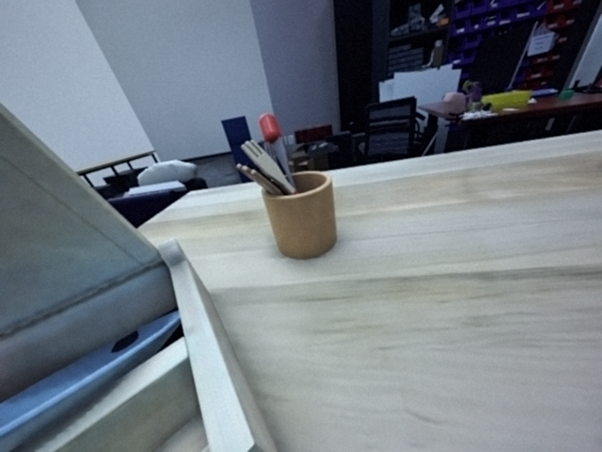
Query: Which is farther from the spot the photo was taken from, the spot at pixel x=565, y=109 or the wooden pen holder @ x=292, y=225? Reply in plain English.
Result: the spot at pixel x=565, y=109
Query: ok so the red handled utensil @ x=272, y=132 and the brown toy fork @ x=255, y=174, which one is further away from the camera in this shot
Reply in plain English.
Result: Looks like the red handled utensil.
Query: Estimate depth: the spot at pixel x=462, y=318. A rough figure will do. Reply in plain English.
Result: Its depth is about 10 centimetres.
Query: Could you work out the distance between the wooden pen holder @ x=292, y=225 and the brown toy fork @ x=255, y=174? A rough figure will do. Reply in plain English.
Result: Around 5 centimetres.
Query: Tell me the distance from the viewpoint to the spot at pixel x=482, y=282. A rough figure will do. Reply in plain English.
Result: 12 centimetres, roughly.
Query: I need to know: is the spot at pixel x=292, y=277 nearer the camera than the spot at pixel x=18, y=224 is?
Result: nope
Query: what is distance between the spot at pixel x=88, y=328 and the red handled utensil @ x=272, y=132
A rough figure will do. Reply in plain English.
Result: About 18 centimetres.
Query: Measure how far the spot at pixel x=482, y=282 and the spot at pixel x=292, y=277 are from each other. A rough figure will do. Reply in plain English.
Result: About 12 centimetres, straight-line.
